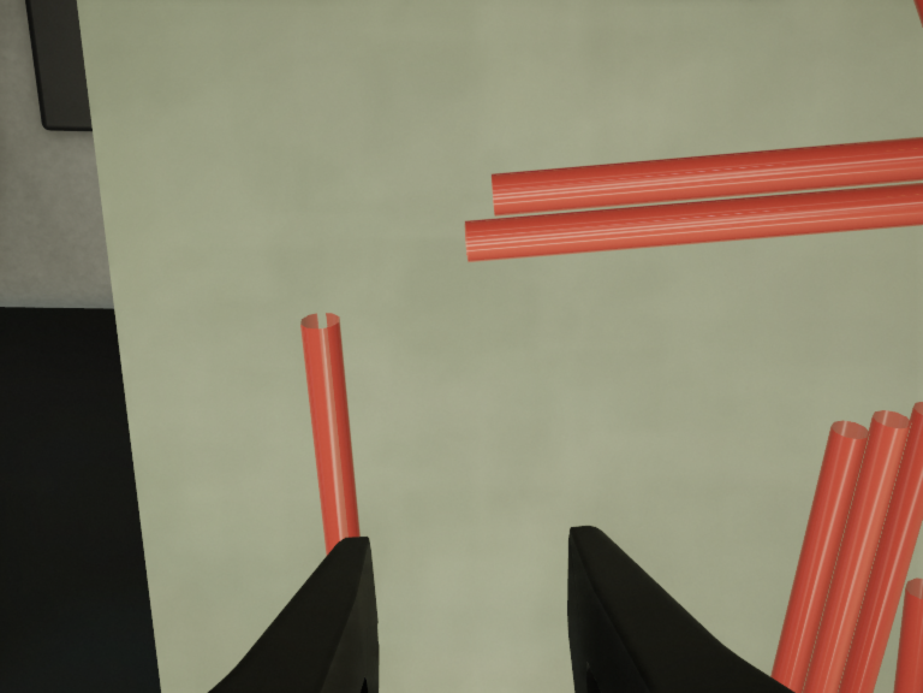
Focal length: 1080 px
**how far left-right is pixel column 749, row 465 relative to the hand
Give it in meters. A rough figure will do. Format: JSON Positive means left.**
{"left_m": -0.04}

**left shift needed to align gripper with pixel column 379, row 495? Format: JSON**
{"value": true}

**Relative to the gripper, where exactly is pixel column 406, row 53: left/right, above/below, ahead/behind (meters)? A rough figure will do. Format: JSON Count left and down and forward as positive.**
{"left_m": 0.01, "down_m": -0.04, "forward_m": 0.05}

